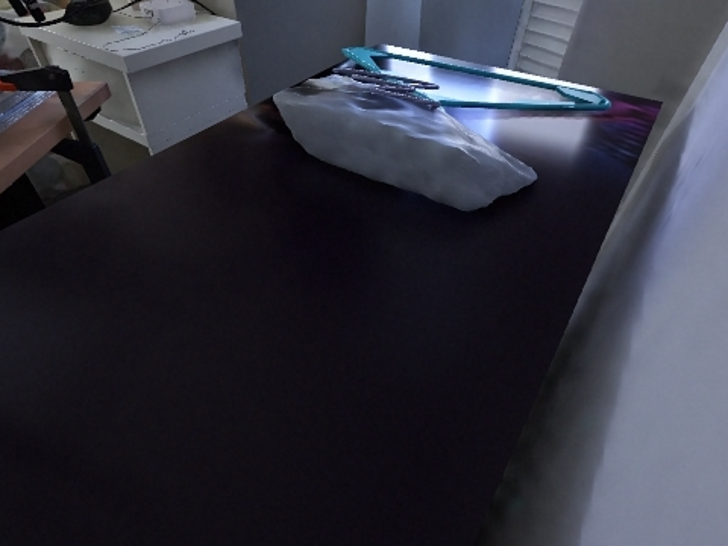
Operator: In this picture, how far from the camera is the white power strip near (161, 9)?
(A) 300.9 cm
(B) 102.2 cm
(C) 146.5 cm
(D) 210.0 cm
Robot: B
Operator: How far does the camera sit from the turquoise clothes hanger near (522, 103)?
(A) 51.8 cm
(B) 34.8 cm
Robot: A
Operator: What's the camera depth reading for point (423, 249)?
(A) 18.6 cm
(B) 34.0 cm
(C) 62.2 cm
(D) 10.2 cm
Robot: B
